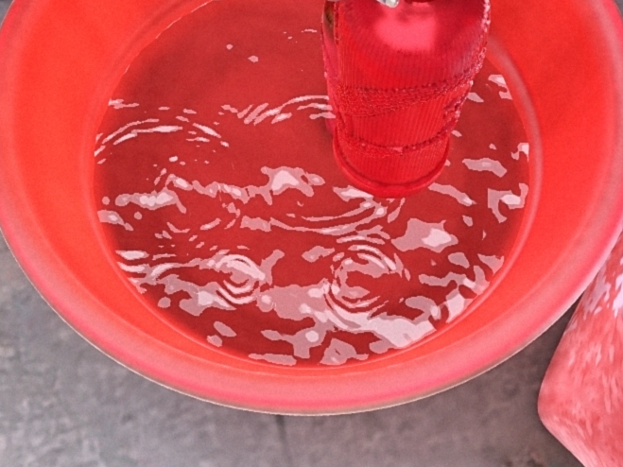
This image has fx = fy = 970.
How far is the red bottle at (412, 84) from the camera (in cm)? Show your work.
Real size ≈ 7.7 cm
Endpoints: (336, 84), (471, 85)
Apparent size = sqrt((471 - 336)^2 + (85 - 84)^2) = 135 px
Depth = focal length * real size / apparent size = 970 * 7.7 / 135 = 55.3 cm
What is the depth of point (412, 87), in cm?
50.6
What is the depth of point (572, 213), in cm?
64.8
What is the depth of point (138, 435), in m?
0.713
